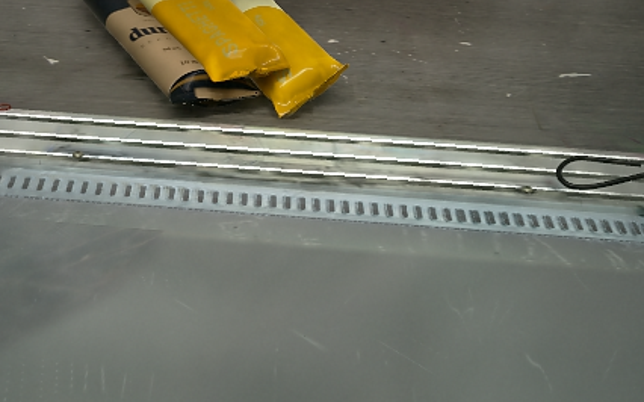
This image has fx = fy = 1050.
What is the distance between the camera and pixel (x=534, y=18)?
1.17 meters
For this image, determine the depth of the black beige pasta bag at (x=130, y=26).
0.97 meters
Which has the larger distance to the camera, pixel (x=600, y=50) or pixel (x=53, y=86)?
pixel (x=600, y=50)
How long would a straight line from the black beige pasta bag at (x=130, y=26) to pixel (x=619, y=27) be?
0.53 meters
What's the depth of pixel (x=295, y=151) in this frame?
0.86 meters
At what distance from the camera does pixel (x=213, y=118) appear?
0.90 meters
